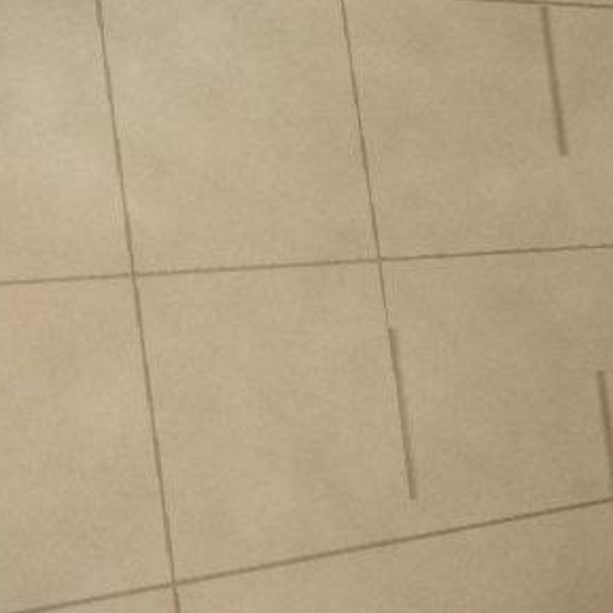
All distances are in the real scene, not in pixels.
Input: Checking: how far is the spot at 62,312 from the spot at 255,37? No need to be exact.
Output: about 41cm
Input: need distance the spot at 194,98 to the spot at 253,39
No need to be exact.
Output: about 11cm
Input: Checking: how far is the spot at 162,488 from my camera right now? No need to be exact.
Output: about 110cm
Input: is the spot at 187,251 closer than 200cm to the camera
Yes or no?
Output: yes
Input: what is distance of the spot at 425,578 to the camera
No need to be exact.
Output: about 123cm
